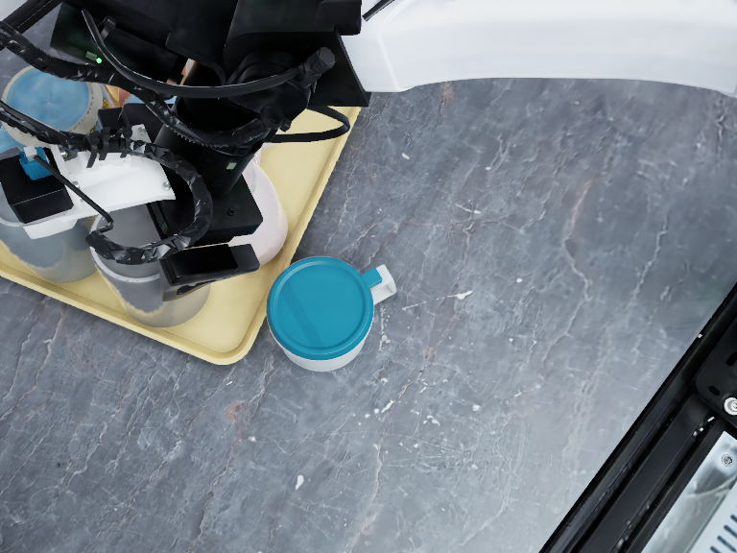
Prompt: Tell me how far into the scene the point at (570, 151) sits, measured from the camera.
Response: 68.6 cm.

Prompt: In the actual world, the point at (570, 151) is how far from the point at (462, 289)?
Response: 18.6 cm.

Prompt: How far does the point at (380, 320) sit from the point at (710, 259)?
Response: 32.5 cm.

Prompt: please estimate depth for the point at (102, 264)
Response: 50.4 cm.

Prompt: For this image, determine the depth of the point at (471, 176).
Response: 67.3 cm.

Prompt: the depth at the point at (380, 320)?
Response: 62.7 cm.

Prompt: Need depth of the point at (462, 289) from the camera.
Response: 63.8 cm.

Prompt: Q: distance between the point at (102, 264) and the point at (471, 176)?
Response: 35.5 cm.

